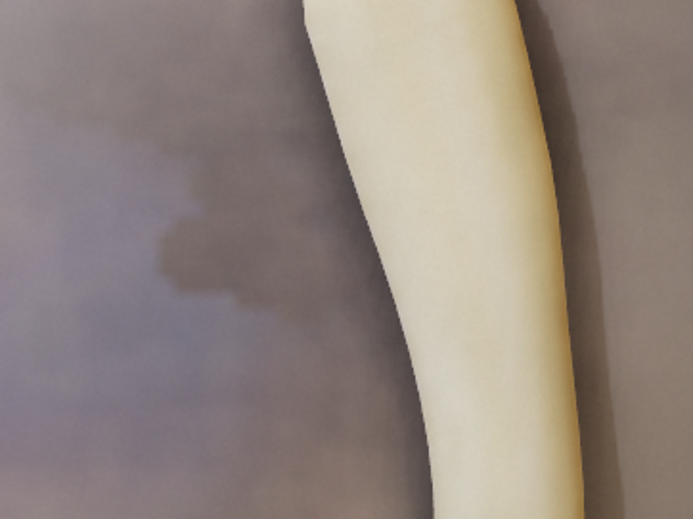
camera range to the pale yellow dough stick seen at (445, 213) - 189 millimeters.
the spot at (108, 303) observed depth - 214 millimeters.
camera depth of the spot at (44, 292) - 213 millimeters.
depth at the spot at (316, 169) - 211 millimeters.
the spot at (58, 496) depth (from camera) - 221 millimeters.
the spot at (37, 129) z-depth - 207 millimeters.
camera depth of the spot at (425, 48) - 181 millimeters.
